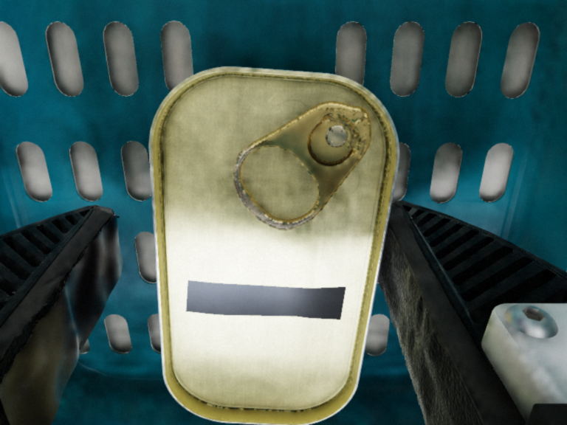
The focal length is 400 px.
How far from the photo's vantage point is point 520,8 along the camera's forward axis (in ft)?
0.405

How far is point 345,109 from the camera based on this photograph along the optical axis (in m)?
0.088

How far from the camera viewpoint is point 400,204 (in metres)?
0.120

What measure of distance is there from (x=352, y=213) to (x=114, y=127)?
0.293 feet

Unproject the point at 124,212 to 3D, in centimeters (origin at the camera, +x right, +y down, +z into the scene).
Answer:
(-5.9, 0.0, 14.9)

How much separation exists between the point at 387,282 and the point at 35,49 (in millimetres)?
130

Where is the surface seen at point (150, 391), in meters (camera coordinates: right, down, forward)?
(-0.059, 0.079, 0.179)

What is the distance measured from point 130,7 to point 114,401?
155 mm

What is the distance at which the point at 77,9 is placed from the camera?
0.406 feet

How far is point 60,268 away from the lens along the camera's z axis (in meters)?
0.091

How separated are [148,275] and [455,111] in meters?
0.131

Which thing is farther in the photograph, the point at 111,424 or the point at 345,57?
the point at 111,424

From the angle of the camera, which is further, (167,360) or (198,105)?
(167,360)

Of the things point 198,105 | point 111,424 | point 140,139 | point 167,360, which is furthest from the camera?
point 111,424

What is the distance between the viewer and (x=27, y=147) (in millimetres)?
143

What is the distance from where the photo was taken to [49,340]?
0.079 m

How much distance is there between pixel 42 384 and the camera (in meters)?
0.077

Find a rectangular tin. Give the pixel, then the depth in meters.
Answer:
(241, 244), 0.101 meters
